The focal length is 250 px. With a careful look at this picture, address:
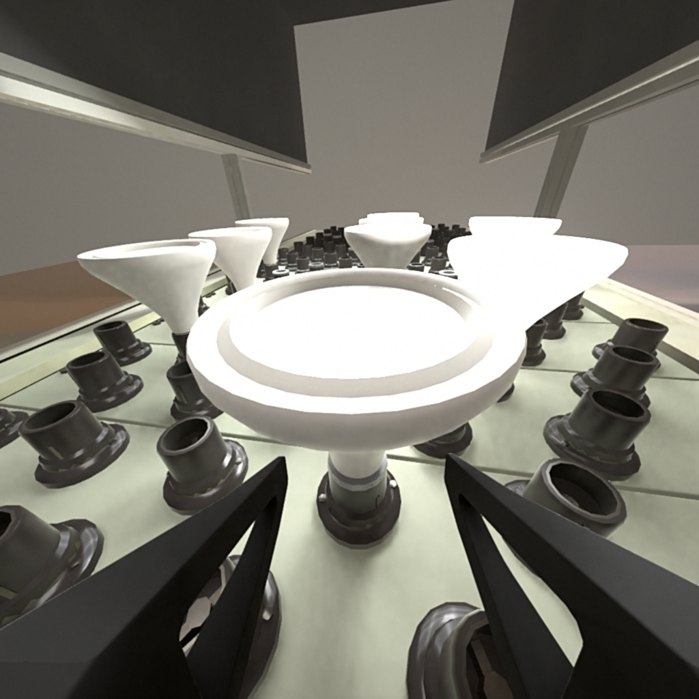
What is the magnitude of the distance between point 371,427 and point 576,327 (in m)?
0.490

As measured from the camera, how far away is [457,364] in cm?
6.6

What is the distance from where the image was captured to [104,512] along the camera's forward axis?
178 mm

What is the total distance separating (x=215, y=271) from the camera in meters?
0.736

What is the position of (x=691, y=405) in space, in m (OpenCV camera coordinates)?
(0.338, 0.056, 0.243)

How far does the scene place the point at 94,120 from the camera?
0.445 metres

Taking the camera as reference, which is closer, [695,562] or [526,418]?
[695,562]

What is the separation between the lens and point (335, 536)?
15.4 cm

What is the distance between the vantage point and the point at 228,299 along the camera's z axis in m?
0.111

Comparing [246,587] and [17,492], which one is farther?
[17,492]

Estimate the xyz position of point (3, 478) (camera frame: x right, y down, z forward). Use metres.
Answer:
(-0.285, 0.107, 0.203)

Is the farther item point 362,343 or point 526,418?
point 526,418

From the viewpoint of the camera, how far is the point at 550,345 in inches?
13.64

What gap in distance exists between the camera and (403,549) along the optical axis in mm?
153

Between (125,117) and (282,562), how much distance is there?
762mm

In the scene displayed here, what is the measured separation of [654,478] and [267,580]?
0.914 ft

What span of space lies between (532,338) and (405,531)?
0.265 metres
